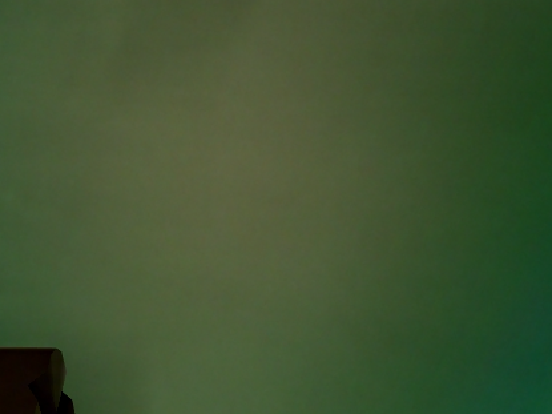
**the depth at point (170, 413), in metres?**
0.182 metres

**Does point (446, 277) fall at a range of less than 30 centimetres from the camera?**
yes

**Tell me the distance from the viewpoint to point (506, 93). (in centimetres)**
16.8 centimetres

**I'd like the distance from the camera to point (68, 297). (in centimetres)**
17.9 centimetres

